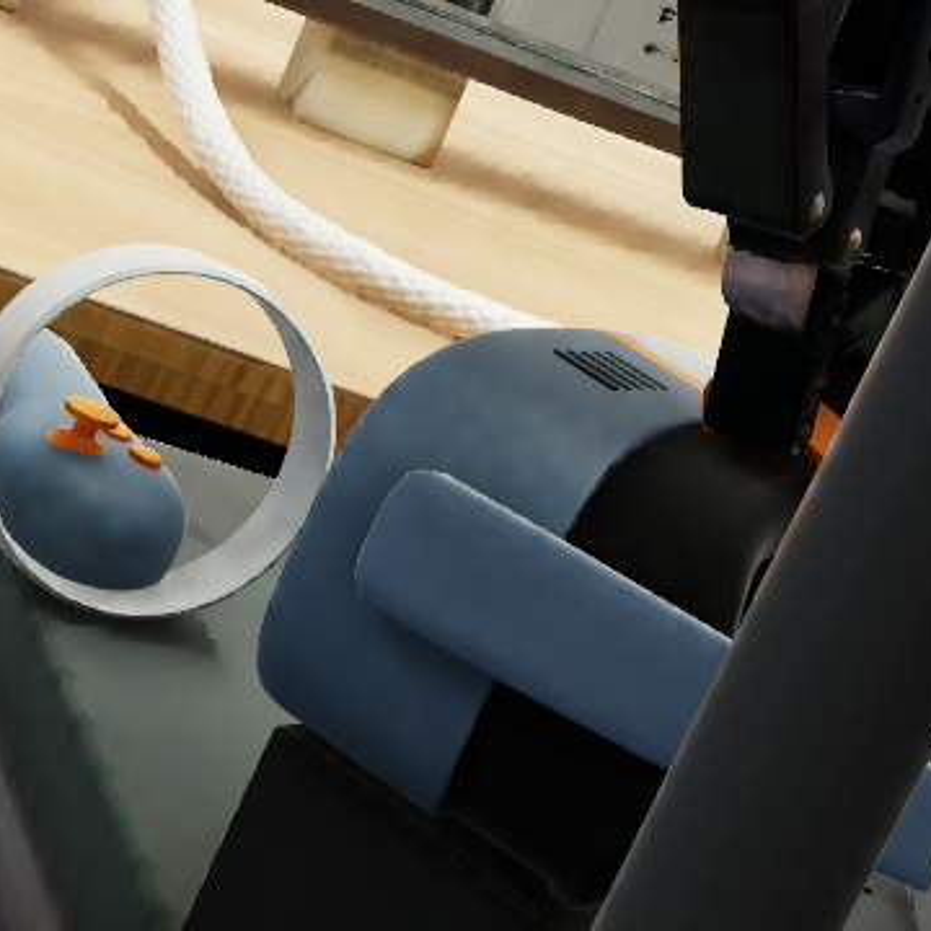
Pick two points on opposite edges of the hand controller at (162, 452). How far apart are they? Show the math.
True size ≈ 9.2 cm
Opposite edges: (34, 281), (257, 578)
Size in the image = √((257 - 34)² + (578 - 281)²) = 371 px
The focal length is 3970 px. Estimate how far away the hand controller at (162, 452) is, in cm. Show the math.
Distance from the camera = focal length × true size / size in the image = 3970 × 9.2 / 371 = 98.4 cm
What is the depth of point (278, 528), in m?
0.98
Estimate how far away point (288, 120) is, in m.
1.55
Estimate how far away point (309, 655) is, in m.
0.77
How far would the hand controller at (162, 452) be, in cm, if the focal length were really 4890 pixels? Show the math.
Distance from the camera = focal length × true size / size in the image = 4890 × 9.2 / 371 = 121.3 cm
